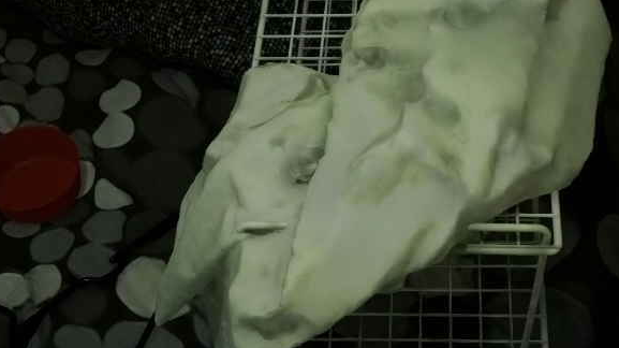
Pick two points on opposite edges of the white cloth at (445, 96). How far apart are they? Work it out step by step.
True span ≈ 43.7 cm
Endpoints: (164, 272), (600, 1)
Apparent span = √((600 - 164)² + (272 - 1)²) = 513 px
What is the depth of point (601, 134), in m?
1.286
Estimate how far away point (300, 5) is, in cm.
135.6
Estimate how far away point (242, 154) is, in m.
0.857
